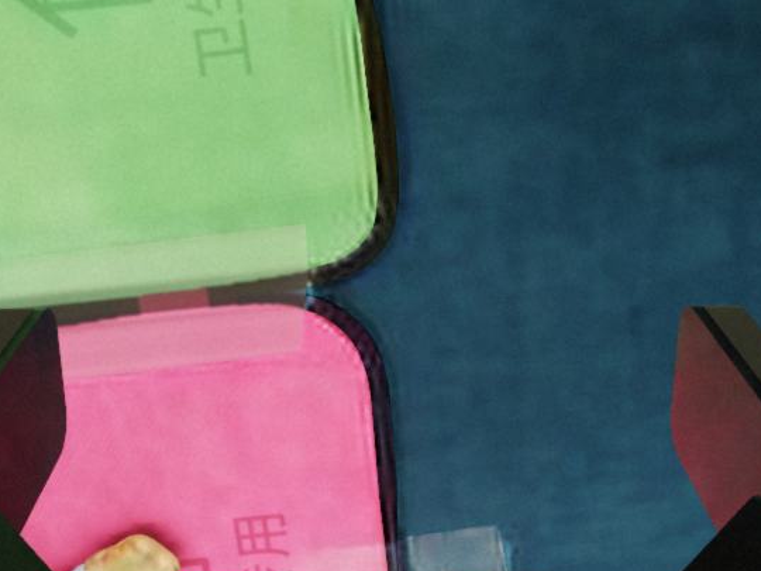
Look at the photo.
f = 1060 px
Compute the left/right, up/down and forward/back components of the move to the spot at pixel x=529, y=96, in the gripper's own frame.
2.5 inches right, 0.8 inches down, 10.7 inches forward
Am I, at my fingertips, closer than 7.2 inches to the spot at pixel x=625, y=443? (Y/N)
N
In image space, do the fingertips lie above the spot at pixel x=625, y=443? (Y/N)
Y
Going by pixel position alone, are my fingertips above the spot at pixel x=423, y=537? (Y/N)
Y
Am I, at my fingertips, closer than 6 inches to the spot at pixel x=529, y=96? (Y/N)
N
